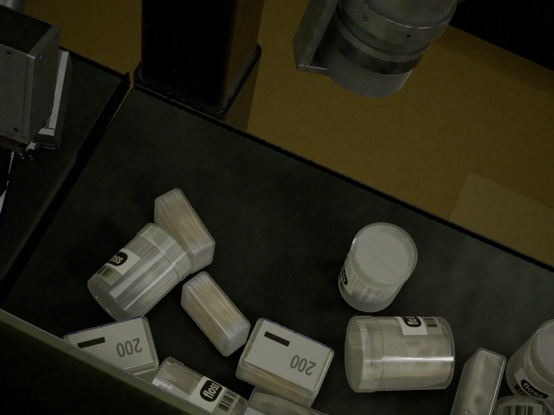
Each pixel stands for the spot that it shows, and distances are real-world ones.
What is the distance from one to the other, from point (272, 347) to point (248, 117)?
90.8 centimetres

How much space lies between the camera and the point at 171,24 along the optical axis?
143.1cm

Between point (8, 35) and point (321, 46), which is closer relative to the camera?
point (8, 35)

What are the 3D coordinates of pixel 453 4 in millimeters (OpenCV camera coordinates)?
(125, -144, 724)

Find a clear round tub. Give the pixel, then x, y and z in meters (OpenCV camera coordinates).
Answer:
(141, 275), at (-0.125, 0.063, 0.943)

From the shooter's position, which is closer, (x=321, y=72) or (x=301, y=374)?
(x=321, y=72)

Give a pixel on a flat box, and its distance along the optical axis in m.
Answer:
[476, 388], 0.941 m

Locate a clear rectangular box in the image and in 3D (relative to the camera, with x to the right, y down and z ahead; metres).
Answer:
(229, 321), at (-0.044, 0.105, 0.944)

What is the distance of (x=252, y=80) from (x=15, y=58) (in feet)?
3.184

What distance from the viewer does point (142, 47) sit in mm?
1520

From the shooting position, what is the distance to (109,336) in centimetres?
91.8

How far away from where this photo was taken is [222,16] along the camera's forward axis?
136.4cm

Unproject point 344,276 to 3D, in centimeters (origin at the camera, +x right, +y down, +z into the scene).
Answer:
(6.5, 6.7, 99.6)

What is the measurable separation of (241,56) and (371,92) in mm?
785

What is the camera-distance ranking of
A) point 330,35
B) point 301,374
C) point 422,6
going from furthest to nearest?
1. point 301,374
2. point 330,35
3. point 422,6

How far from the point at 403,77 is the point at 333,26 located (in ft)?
0.221

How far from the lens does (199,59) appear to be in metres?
1.473

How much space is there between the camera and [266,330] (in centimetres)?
94.3

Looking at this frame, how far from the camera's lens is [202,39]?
4.686 ft

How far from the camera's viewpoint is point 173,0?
1.382 metres
